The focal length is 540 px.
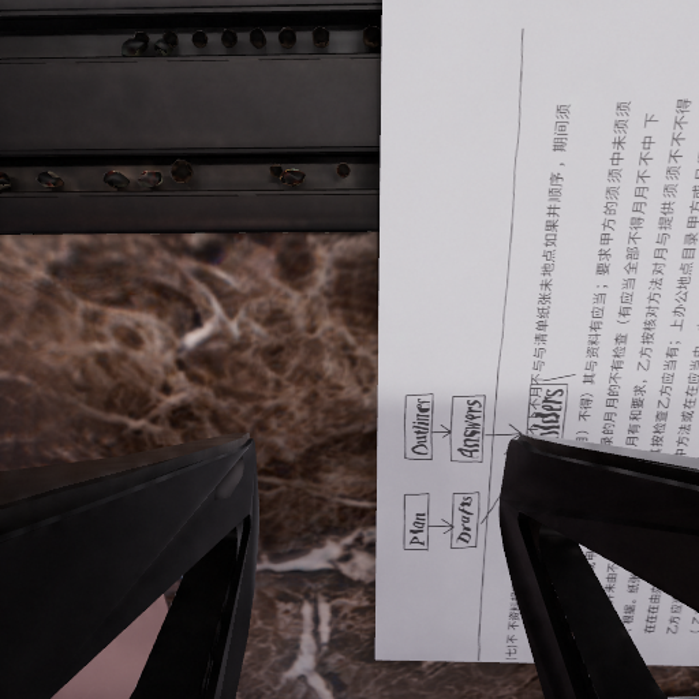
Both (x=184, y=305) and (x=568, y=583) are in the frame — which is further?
(x=184, y=305)

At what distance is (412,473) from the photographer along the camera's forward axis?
0.150 metres

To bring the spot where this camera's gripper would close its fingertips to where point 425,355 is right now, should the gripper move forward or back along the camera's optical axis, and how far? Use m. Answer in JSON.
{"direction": "forward", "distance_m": 0.055}

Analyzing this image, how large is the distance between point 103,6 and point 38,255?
0.061 metres

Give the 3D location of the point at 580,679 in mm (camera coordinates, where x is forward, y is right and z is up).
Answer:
(60, 26, -37)

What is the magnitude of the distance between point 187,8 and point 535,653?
14.2 cm

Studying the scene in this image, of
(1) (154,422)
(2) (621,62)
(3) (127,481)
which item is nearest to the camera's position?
(3) (127,481)

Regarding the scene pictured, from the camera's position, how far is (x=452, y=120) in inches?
4.90

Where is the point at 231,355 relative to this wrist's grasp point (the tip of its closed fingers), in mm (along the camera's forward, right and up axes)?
(59, -37, 19)

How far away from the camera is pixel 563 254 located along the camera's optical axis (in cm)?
13.2

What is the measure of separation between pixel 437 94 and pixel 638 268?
0.212 feet

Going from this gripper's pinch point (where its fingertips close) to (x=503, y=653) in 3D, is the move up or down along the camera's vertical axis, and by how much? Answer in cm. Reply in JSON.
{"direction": "down", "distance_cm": 7.3}

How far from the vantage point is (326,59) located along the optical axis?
12.4cm

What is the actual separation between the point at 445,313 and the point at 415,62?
2.31 inches

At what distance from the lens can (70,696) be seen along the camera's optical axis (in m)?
0.176

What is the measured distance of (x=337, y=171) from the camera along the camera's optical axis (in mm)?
134

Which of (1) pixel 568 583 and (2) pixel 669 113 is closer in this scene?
(1) pixel 568 583

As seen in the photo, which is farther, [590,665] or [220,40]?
[220,40]

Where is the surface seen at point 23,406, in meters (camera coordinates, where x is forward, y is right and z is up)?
(0.150, -0.091, -0.016)

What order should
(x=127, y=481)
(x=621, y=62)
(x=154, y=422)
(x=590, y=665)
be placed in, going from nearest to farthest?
1. (x=127, y=481)
2. (x=590, y=665)
3. (x=621, y=62)
4. (x=154, y=422)

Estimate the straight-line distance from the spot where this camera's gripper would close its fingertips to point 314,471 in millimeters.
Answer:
71

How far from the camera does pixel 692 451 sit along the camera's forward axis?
5.75 inches

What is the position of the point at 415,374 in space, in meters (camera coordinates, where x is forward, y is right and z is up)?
(0.142, 0.018, -0.007)

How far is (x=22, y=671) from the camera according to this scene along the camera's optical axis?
0.086 ft

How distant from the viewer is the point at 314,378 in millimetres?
146

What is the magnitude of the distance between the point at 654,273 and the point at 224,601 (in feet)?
0.405

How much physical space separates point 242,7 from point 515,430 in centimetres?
12.4
